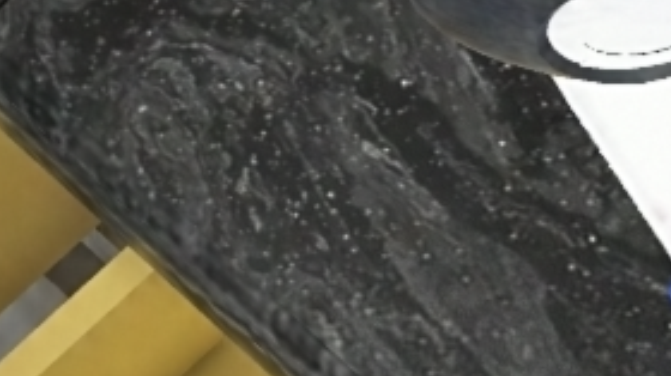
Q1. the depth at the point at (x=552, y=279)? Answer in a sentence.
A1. The camera is separated from the point at (x=552, y=279) by 1.30 m.

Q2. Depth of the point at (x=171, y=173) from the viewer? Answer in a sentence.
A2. The distance between the camera and the point at (x=171, y=173) comes out to 1.33 m.

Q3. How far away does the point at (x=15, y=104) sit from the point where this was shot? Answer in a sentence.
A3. In this image, the depth of the point at (x=15, y=104) is roughly 1.35 m.

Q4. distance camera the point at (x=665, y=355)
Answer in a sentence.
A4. The point at (x=665, y=355) has a depth from the camera of 1.28 m.

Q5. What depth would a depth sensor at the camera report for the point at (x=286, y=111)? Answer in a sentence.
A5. From where the picture was taken, the point at (x=286, y=111) is about 1.33 m away.

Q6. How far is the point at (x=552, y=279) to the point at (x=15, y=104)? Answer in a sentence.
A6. distance from the point at (x=552, y=279) to the point at (x=15, y=104) is roughly 0.19 m

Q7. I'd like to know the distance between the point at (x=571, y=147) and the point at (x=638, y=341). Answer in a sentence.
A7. The 3D distance between the point at (x=571, y=147) and the point at (x=638, y=341) comes to 0.07 m.

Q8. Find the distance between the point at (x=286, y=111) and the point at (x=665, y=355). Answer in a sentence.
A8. A straight line from the point at (x=286, y=111) to the point at (x=665, y=355) would be 0.15 m long.

